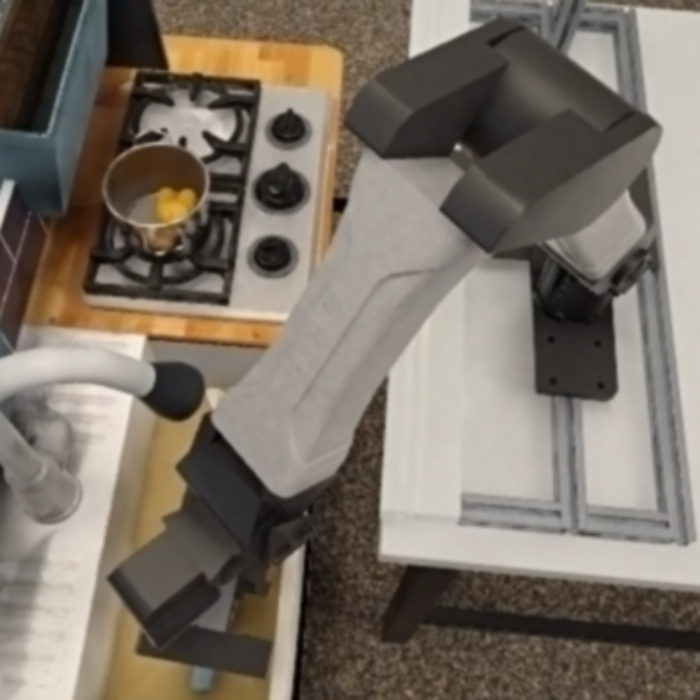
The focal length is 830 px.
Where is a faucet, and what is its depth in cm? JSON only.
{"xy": [170, 387], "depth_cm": 54.7}
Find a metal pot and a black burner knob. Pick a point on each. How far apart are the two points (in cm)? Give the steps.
Metal pot: at (127, 187), depth ≈ 76.7 cm
Black burner knob: at (286, 185), depth ≈ 80.6 cm
Offset across the image ≈ 14.5 cm
Depth offset = 80.6 - 76.7 = 3.9 cm
Straight-line distance = √(offset across the image² + depth offset²) = √(14.5² + 3.9²) = 15.0 cm
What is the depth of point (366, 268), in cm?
37.1
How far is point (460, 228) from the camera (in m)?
0.337
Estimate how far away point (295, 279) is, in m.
0.782
